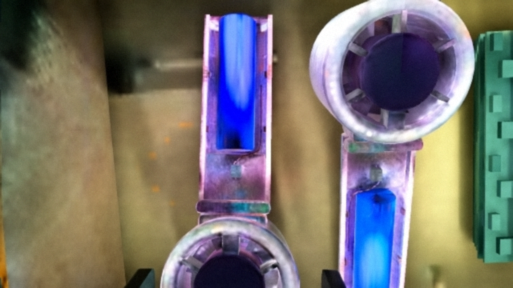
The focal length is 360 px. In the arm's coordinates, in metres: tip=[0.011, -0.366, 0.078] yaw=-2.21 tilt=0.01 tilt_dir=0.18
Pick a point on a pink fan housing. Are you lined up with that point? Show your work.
Pink fan housing: pixel (229, 83)
Going straight down, the gripper lands at: (243, 251)
Error right in the image ≈ -0.006 m
Error up in the image ≈ 0.089 m
Image right, in the arm's axes = (cos(yaw), sin(yaw)) = (cos(-2.21), sin(-2.21)) = (-0.597, -0.803)
Image up, in the arm's axes = (-sin(yaw), cos(yaw)) = (0.803, -0.597)
Move = error right * image right + error up * image up = -0.006 * (-0.597, -0.803) + 0.089 * (0.803, -0.597) = (0.075, -0.048) m
New position = tip + move = (0.011, -0.366) + (0.075, -0.048) = (0.086, -0.414) m
Distance to move = sqrt(0.075^2 + (-0.048)^2) = 0.089 m
Lined up (within 0.02 m)? 0.089 >= 0.02, so no
